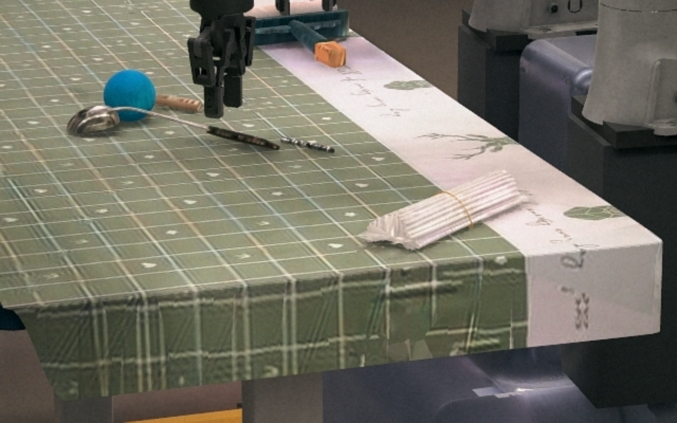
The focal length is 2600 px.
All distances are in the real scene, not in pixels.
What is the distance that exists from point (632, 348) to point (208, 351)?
74.6 centimetres

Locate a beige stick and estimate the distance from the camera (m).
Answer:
(181, 104), 3.218 m

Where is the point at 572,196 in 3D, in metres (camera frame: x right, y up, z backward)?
(0.258, 0.017, -2.870)

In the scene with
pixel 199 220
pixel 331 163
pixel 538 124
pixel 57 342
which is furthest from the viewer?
pixel 538 124

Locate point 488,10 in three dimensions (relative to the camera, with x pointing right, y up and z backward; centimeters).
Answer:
(20.5, 27.6, -356.1)

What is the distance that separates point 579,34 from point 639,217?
50.3cm

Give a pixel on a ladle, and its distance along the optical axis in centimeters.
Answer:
(102, 122), 310.6 centimeters

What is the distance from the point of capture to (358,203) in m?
2.846

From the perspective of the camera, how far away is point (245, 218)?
9.170ft

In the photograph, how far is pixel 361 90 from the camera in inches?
130.55

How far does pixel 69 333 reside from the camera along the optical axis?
8.336ft

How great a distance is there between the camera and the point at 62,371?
2.550 m

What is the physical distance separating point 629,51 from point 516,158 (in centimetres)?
19.5

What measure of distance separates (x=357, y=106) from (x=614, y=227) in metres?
0.572

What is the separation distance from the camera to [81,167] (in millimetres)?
2984

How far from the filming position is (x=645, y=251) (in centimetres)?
270.8

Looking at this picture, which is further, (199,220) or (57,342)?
(199,220)

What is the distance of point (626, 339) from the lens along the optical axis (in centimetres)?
315.2

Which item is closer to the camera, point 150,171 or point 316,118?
point 150,171
